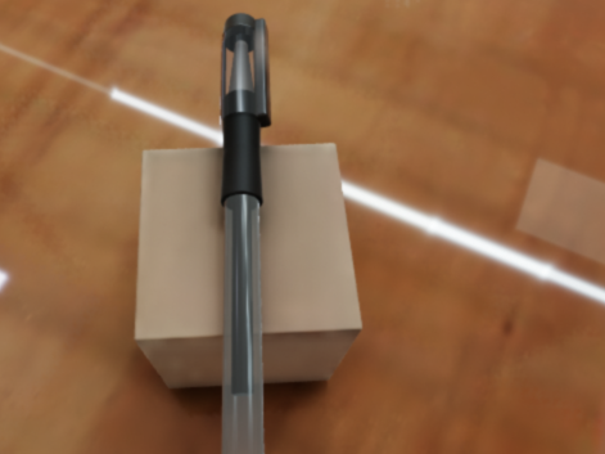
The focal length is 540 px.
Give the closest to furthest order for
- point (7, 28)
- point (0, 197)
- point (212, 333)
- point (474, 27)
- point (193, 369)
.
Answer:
point (212, 333) → point (193, 369) → point (0, 197) → point (7, 28) → point (474, 27)

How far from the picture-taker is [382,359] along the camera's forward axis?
0.656ft

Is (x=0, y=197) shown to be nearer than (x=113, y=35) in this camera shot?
Yes

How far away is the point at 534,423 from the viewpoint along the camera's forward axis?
19.4 cm

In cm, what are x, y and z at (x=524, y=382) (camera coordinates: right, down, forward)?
(8.1, 5.7, 20.1)

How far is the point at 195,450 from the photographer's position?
17.9 cm

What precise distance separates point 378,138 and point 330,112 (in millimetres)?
25

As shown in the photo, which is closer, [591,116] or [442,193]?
[442,193]

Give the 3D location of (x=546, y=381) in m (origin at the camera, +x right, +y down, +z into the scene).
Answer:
(0.089, 0.056, 0.202)

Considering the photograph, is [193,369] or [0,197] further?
[0,197]

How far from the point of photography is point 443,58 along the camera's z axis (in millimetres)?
273

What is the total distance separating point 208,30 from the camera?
0.27m

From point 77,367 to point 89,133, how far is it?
0.10m

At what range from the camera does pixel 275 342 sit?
14.3 cm

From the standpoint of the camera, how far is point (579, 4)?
0.30 meters

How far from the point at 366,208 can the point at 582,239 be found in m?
0.09

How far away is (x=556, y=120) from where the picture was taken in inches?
10.25

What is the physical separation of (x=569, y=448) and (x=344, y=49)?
195mm

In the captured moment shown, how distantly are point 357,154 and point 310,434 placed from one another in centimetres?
12.0

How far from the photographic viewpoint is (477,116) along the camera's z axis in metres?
0.26

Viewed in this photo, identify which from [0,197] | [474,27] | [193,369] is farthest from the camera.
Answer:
[474,27]

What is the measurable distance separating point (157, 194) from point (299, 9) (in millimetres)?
170

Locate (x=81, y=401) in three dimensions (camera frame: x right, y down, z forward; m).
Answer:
(-0.078, 0.062, 0.182)
